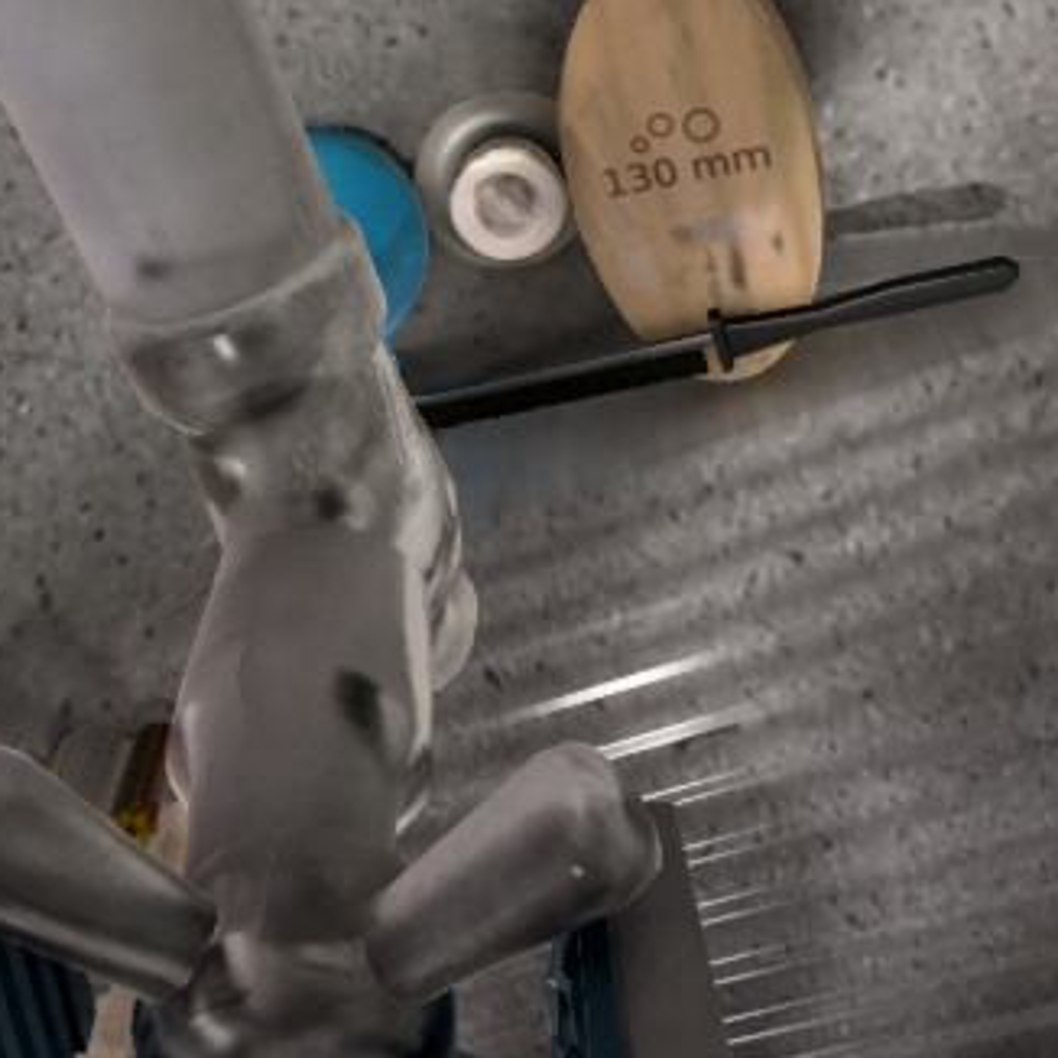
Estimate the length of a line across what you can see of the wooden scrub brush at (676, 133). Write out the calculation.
Real span ≈ 6.9 cm
Opposite edges: (561, 159), (813, 103)
Apparent span = sqrt((813 - 561)^2 + (159 - 103)^2) = 258 px
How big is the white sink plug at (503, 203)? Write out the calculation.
Real span ≈ 3.5 cm
Opposite edges: (467, 240), (548, 159)
Apparent span = sqrt((548 - 467)^2 + (240 - 159)^2) = 115 px
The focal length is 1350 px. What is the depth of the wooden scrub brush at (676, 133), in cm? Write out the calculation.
Distance from the camera = focal length * real span / apparent span = 1350 * 6.9 / 258 = 36.1 cm
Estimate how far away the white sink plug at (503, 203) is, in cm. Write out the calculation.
Distance from the camera = focal length * real span / apparent span = 1350 * 3.5 / 115 = 41.1 cm
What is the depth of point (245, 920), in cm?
9.0
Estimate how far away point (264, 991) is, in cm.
8.7
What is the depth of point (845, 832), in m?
0.418
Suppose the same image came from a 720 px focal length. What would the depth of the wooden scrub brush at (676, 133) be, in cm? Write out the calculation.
Distance from the camera = focal length * real span / apparent span = 720 * 6.9 / 258 = 19.3 cm
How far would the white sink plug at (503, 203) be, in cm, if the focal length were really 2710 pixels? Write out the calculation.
Distance from the camera = focal length * real span / apparent span = 2710 * 3.5 / 115 = 82.5 cm
